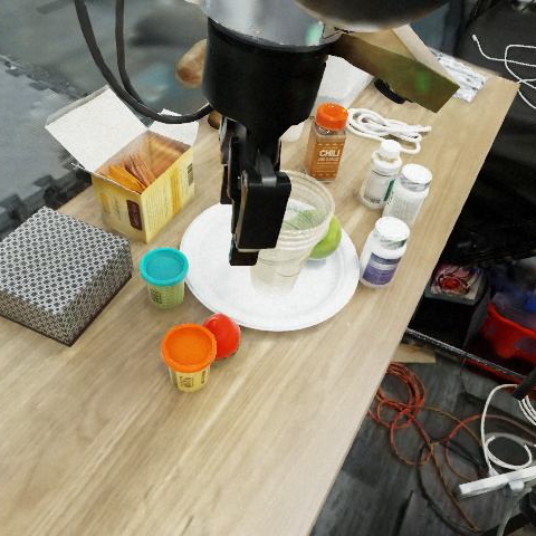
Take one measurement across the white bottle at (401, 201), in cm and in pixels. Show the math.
Physical span ~ 4.6 cm
Opposite edges: (388, 196), (420, 209)
Span in pixels = sqrt((420 - 388)**2 + (209 - 196)**2) = 35 px
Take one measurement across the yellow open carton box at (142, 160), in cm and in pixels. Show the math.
Physical span ~ 17.7 cm
Opposite edges: (100, 89), (175, 215)
Span in pixels = sqrt((175 - 100)**2 + (215 - 89)**2) = 147 px
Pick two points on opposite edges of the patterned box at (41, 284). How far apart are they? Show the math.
Physical span ~ 12.4 cm
Opposite edges: (24, 324), (72, 217)
Span in pixels = sqrt((72 - 24)**2 + (324 - 217)**2) = 117 px
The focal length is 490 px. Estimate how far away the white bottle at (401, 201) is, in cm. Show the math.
Distance = focal length * physical span / span in pixels = 490 * 4.6 / 35 = 64.4 cm
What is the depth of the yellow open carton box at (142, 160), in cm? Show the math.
Distance = focal length * physical span / span in pixels = 490 * 17.7 / 147 = 59.0 cm
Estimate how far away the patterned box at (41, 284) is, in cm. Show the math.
Distance = focal length * physical span / span in pixels = 490 * 12.4 / 117 = 51.9 cm
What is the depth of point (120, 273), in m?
0.54
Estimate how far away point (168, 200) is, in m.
0.61
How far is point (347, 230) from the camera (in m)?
0.67
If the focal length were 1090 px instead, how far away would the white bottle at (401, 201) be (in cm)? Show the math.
Distance = focal length * physical span / span in pixels = 1090 * 4.6 / 35 = 143.3 cm
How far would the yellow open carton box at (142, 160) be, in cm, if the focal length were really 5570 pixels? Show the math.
Distance = focal length * physical span / span in pixels = 5570 * 17.7 / 147 = 670.7 cm
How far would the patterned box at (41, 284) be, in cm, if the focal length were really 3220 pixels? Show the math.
Distance = focal length * physical span / span in pixels = 3220 * 12.4 / 117 = 341.3 cm
